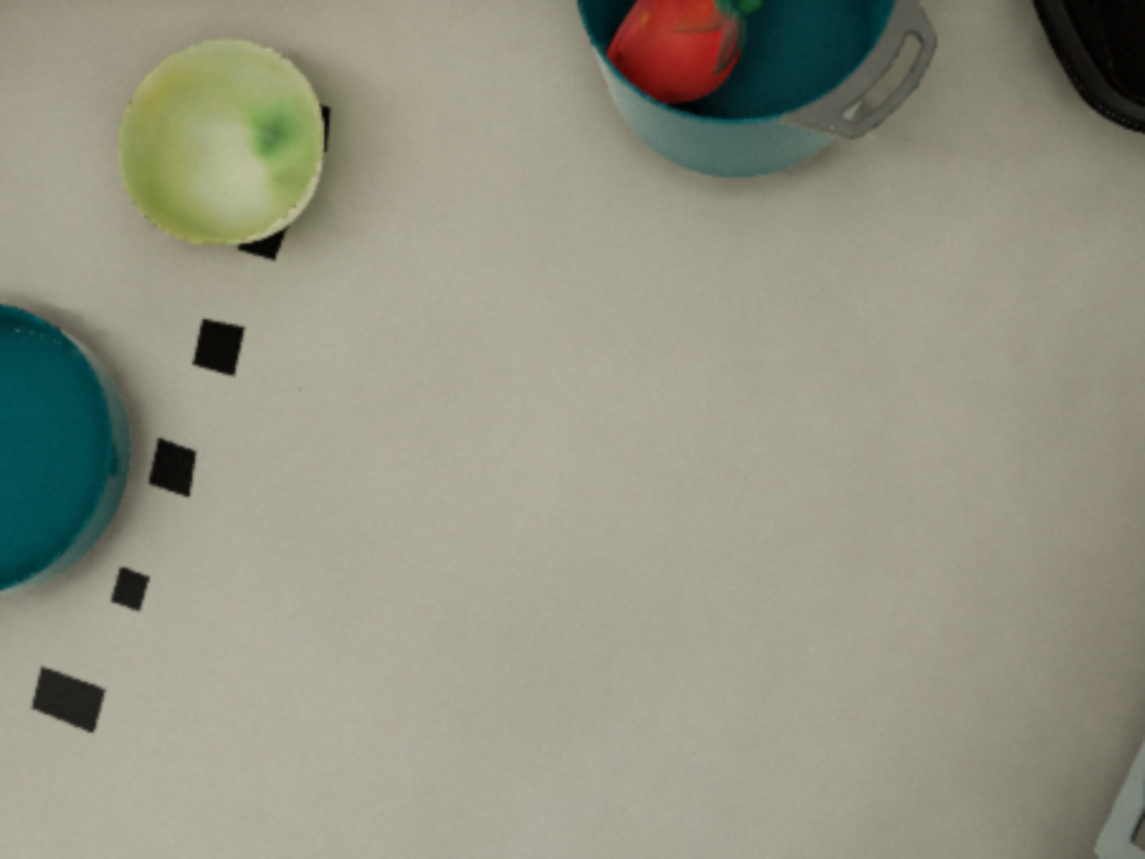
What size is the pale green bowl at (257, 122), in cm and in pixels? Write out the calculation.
Real span ≈ 7.7 cm
Edge pixels: (221, 40), (221, 245)
Apparent span = 245 − 40 = 205 px
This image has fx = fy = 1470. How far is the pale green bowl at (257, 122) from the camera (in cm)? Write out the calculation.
Depth = focal length × real span ÷ apparent span = 1470 × 7.7 ÷ 205 = 55.2 cm
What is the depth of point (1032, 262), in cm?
56.9
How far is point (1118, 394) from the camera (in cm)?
56.2
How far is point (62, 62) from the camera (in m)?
0.603
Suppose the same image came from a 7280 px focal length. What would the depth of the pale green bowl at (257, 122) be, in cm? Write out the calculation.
Depth = focal length × real span ÷ apparent span = 7280 × 7.7 ÷ 205 = 273.4 cm
